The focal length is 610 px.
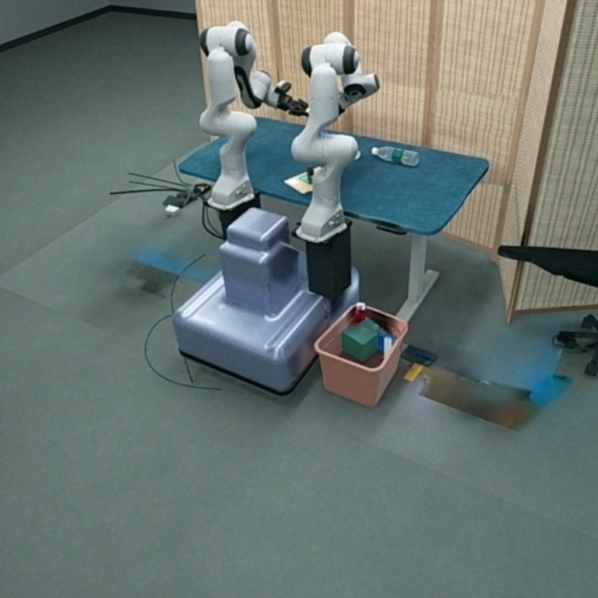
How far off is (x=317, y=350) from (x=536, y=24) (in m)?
1.712

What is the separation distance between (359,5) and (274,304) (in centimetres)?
164.1

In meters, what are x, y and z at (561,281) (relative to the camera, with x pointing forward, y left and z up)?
(2.900, -1.254, 0.084)

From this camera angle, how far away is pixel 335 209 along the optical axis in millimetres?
2456

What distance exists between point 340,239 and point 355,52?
73.3cm

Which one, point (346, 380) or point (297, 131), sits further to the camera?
point (297, 131)

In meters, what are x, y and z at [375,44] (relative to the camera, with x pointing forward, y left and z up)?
(3.172, -0.401, 1.331)

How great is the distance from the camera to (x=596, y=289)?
294.1 cm

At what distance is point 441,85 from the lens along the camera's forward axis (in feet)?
10.181

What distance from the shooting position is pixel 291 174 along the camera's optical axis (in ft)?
9.648

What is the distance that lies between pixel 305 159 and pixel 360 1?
1266 mm

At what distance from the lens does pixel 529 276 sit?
113.37 inches

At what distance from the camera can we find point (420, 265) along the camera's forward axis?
303.8 centimetres

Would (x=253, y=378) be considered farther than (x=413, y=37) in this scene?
No

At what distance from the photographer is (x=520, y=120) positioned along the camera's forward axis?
2916 mm

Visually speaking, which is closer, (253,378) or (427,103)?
(253,378)

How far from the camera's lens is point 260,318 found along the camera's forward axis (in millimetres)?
2662

